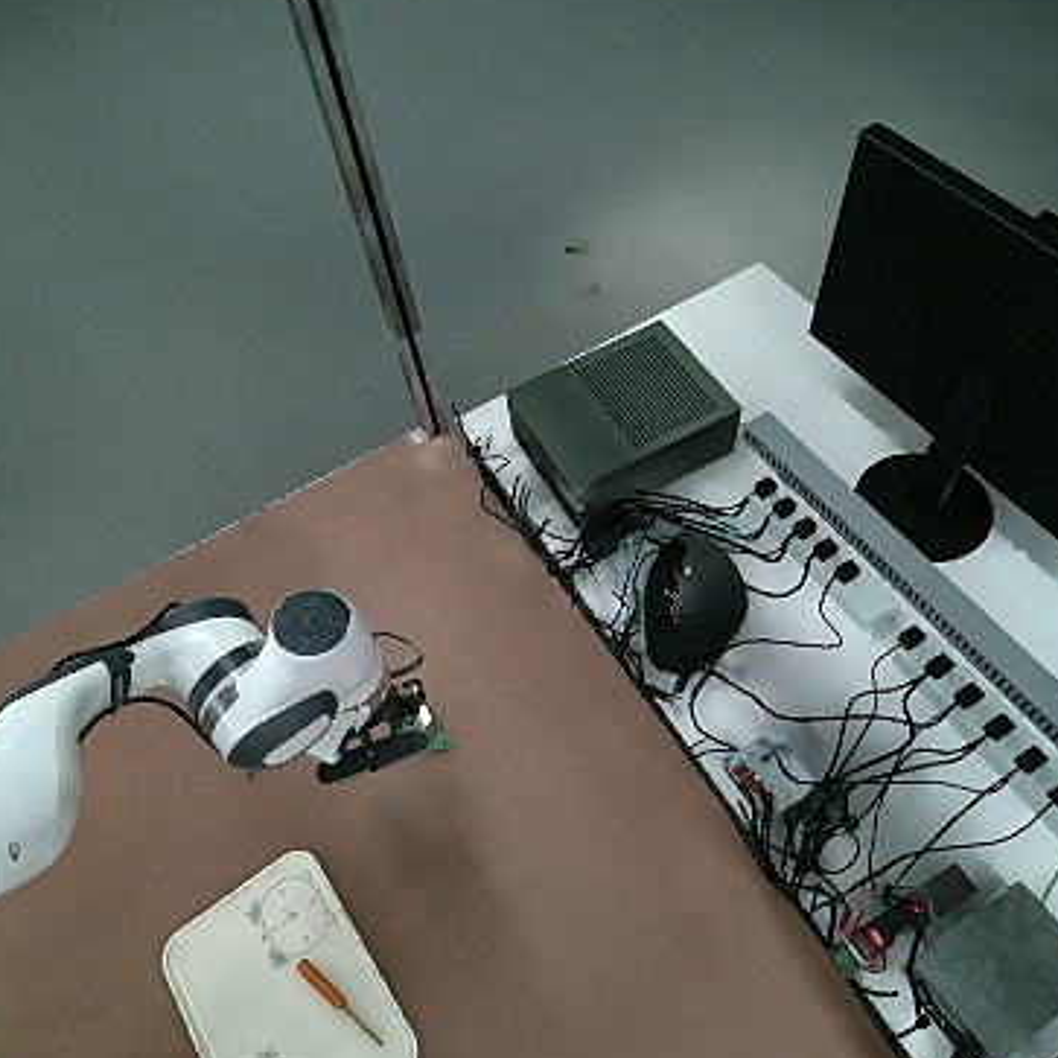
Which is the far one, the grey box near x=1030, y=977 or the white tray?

The white tray

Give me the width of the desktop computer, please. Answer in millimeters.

316 mm

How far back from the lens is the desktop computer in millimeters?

1361 mm

